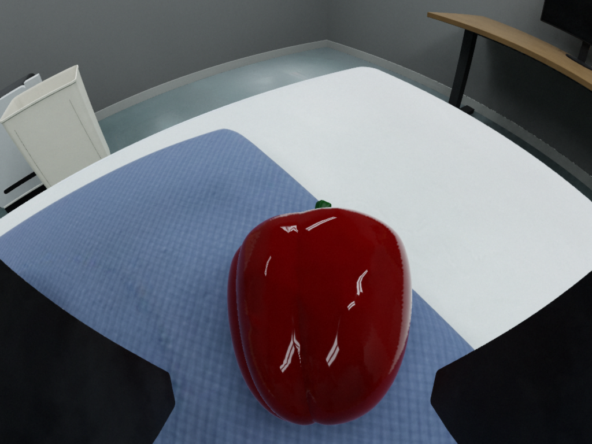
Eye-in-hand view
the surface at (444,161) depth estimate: 33.0 centimeters
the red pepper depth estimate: 9.7 centimeters
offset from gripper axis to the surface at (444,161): Right 17.4 centimeters, up 9.9 centimeters
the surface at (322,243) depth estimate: 10.6 centimeters
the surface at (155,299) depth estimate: 17.1 centimeters
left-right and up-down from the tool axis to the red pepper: Right 1.3 centimeters, up 2.1 centimeters
